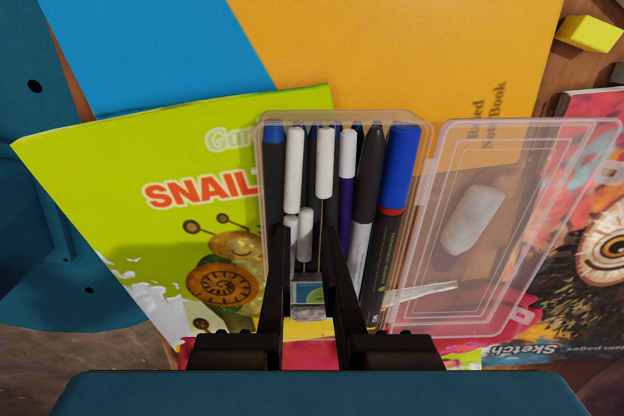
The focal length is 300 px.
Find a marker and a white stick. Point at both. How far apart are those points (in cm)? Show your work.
Marker: pixel (373, 167), depth ≈ 14.5 cm
White stick: pixel (292, 206), depth ≈ 15.5 cm
Offset across the image ≈ 4.4 cm
Depth offset = 15.5 − 14.5 = 1.0 cm
Total distance = √(offset across the image² + depth offset²) = √(4.4² + 1.0²) = 4.5 cm
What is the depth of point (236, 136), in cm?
16.0
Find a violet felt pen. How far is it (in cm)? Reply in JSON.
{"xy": [349, 175], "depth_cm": 15.2}
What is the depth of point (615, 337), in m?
0.269
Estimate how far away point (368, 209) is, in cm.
15.8
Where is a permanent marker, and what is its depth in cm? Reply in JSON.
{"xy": [404, 140], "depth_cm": 13.6}
